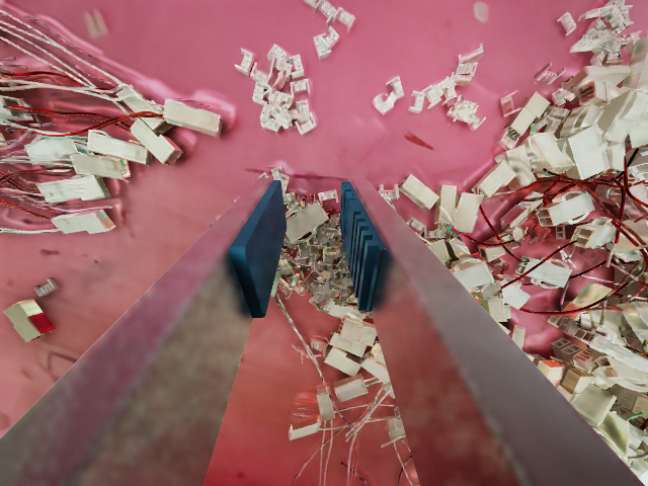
If I'm looking through this camera, how far away is the socket housing at (522, 122)? Report lengths in inches. Answer in JSON.
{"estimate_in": 4.7}
how far between the spot at pixel (106, 158) and the socket housing at (522, 122)
Report lengths in inches. Answer in JSON.
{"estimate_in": 9.8}
Please compute the straight-line distance between the spot at pixel (417, 268) and the spot at pixel (528, 437). Report lengths in inches. Answer in JSON.
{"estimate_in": 0.7}
What's the depth to the spot at pixel (417, 268)? Report lengths in inches. Answer in JSON.
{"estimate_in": 1.2}
Which of the two, the spot at pixel (304, 267) or the spot at pixel (378, 196), is further from the camera? Answer in JSON.
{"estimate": "spot at pixel (304, 267)"}
Tell me the distance between the camera and the spot at pixel (528, 437). Report lengths in inches. Answer in JSON.
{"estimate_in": 0.6}
Give me the depth of the spot at pixel (106, 158). Report lengths in inches. Answer in JSON.
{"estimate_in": 4.3}
